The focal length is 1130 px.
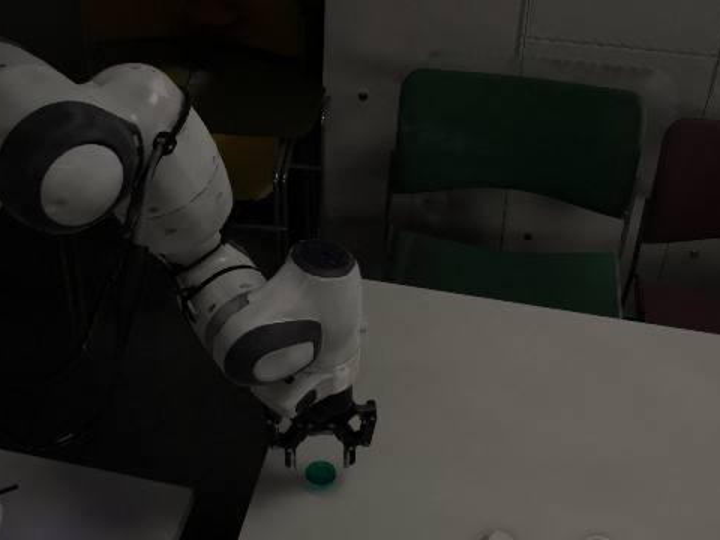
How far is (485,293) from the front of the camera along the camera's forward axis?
2.156 meters

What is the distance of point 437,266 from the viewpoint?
2.204 metres

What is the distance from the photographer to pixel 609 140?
7.000 ft

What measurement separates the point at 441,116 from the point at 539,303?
40.4 cm

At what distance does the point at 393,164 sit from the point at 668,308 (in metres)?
0.596

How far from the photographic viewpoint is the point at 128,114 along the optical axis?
0.917 m

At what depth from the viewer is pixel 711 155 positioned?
80.45 inches

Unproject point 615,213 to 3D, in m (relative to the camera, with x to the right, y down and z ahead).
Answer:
(0.506, -0.111, 2.222)

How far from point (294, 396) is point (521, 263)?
1.082m

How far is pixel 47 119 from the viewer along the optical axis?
2.691 ft

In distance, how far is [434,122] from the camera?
85.20 inches

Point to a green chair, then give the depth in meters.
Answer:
[452,137], 2.189 meters

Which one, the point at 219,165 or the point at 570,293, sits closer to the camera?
the point at 219,165

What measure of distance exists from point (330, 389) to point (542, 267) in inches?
41.02

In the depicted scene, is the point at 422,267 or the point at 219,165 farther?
the point at 422,267

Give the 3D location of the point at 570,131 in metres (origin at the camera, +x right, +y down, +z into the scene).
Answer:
(0.403, -0.265, 2.147)

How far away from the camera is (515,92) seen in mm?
2125

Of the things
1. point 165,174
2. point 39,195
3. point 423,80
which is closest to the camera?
point 39,195
